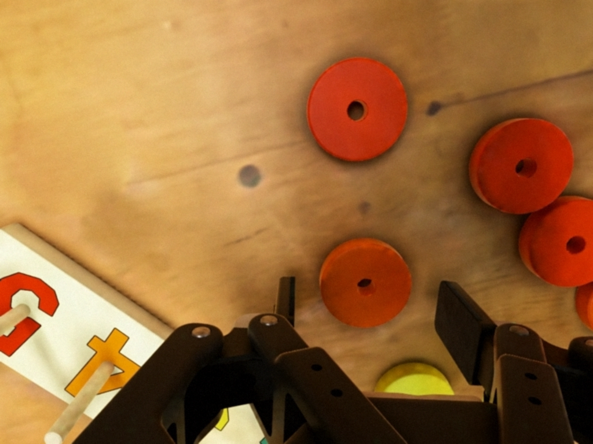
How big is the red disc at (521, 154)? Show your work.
Real span ≈ 3.6 cm
Endpoints: (521, 118), (521, 213)
Span in the image = 213 − 118 = 95 px
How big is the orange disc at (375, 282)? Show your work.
Real span ≈ 3.8 cm
Endpoints: (319, 282), (411, 282)
Span in the image = 411 − 319 = 92 px
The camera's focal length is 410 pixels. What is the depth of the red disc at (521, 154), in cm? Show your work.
Distance from the camera = focal length × real span ÷ span in the image = 410 × 3.6 ÷ 95 = 15.5 cm
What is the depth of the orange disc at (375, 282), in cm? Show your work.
Distance from the camera = focal length × real span ÷ span in the image = 410 × 3.8 ÷ 92 = 16.9 cm
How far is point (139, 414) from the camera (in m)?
0.08
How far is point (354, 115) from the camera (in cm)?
16.3
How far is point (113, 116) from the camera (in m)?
0.16
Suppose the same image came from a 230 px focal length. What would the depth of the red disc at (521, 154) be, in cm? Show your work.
Distance from the camera = focal length × real span ÷ span in the image = 230 × 3.6 ÷ 95 = 8.7 cm
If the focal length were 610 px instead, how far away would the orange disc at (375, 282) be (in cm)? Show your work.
Distance from the camera = focal length × real span ÷ span in the image = 610 × 3.8 ÷ 92 = 25.2 cm
